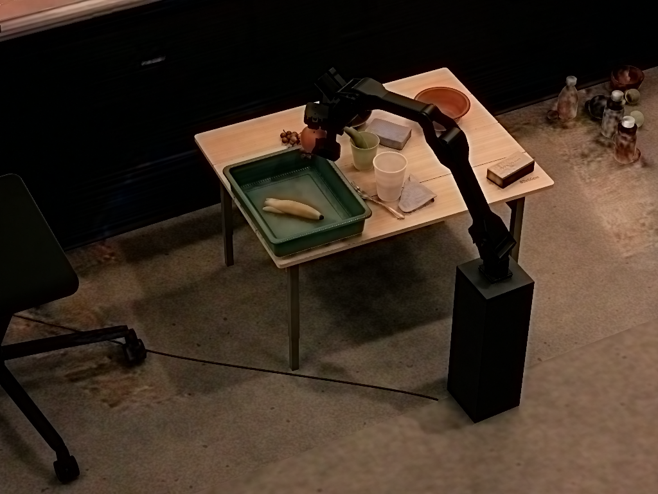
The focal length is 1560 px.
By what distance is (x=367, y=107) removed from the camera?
3773mm

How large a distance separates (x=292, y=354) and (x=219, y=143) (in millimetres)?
612

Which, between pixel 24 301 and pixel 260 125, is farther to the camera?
pixel 260 125

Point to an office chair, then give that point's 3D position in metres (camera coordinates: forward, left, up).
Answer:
[26, 265], at (3.804, 0.739, -0.046)

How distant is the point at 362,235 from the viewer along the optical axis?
3.978 meters

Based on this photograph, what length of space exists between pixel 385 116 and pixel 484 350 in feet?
2.631

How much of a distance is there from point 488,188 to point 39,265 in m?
1.193

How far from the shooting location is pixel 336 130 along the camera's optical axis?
12.779 feet

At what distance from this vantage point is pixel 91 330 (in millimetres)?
4204

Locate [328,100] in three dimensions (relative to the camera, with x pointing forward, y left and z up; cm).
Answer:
(394.0, 0.1, 37.0)

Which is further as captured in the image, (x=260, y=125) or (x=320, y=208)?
(x=260, y=125)

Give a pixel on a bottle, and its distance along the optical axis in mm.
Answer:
(628, 138), 4869 mm

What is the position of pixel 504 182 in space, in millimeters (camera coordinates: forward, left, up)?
(4110, -464, 171)

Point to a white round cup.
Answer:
(395,166)

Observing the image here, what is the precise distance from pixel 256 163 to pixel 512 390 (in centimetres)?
89.9

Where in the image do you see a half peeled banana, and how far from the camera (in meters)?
[283, 204], 4.017 meters

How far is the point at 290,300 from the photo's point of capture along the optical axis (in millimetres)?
4063

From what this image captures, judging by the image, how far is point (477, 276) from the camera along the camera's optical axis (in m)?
3.863

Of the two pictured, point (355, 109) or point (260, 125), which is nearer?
point (355, 109)

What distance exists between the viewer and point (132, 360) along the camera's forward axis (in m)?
4.228

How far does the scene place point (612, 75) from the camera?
5.221 meters
